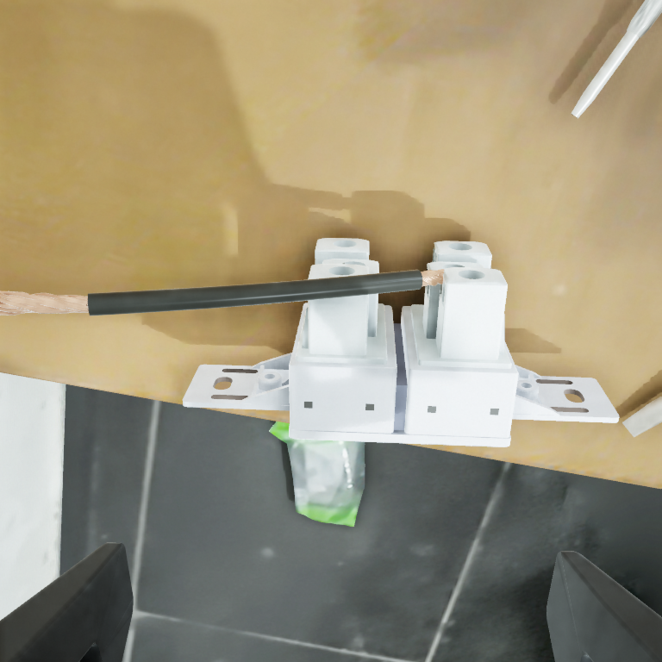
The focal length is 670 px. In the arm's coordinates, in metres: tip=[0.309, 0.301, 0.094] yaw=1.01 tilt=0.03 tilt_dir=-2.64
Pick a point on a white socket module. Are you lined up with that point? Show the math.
White socket module: at (418, 399)
Going straight down, the gripper lands at: (345, 438)
Error right in the image ≈ 0.015 m
Error up in the image ≈ 0.010 m
Image right, in the arm's axes = (cos(yaw), sin(yaw)) = (cos(1.01), sin(1.01)) = (0.532, 0.847)
Image up, in the arm's axes = (-sin(yaw), cos(yaw)) = (-0.847, 0.532)
Move = error right × image right + error up × image up = 0.015 × (0.532, 0.847) + 0.010 × (-0.847, 0.532) = (0.000, 0.018) m
Goal = tip + move = (0.309, 0.301) + (0.000, 0.018) = (0.309, 0.319) m
Distance to move = √(0.000² + 0.018²) = 0.018 m
Lined up (within 0.02 m)? 0.018 < 0.02, so yes
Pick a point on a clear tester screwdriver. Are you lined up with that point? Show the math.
Clear tester screwdriver: at (648, 6)
Going straight down, the gripper lands at: (345, 438)
Error right in the image ≈ 0.058 m
Error up in the image ≈ 0.085 m
Image right, in the arm's axes = (cos(yaw), sin(yaw)) = (cos(1.01), sin(1.01)) = (0.532, 0.847)
Image up, in the arm's axes = (-sin(yaw), cos(yaw)) = (-0.847, 0.532)
Move = error right × image right + error up × image up = 0.058 × (0.532, 0.847) + 0.085 × (-0.847, 0.532) = (-0.041, 0.094) m
Goal = tip + move = (0.309, 0.301) + (-0.041, 0.094) = (0.268, 0.395) m
Distance to move = √((-0.041)² + 0.094²) = 0.103 m
Lined up (within 0.02 m)? 0.103 ≥ 0.02, so no
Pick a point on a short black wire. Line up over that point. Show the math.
Short black wire: at (145, 302)
Going straight down, the gripper lands at: (345, 438)
Error right in the image ≈ -0.036 m
Error up in the image ≈ 0.035 m
Image right, in the arm's axes = (cos(yaw), sin(yaw)) = (cos(1.01), sin(1.01)) = (0.532, 0.847)
Image up, in the arm's axes = (-sin(yaw), cos(yaw)) = (-0.847, 0.532)
Move = error right × image right + error up × image up = -0.036 × (0.532, 0.847) + 0.035 × (-0.847, 0.532) = (-0.049, -0.012) m
Goal = tip + move = (0.309, 0.301) + (-0.049, -0.012) = (0.260, 0.289) m
Distance to move = √((-0.049)² + (-0.012)²) = 0.050 m
Lined up already (within 0.02 m)? 0.050 ≥ 0.02, so no
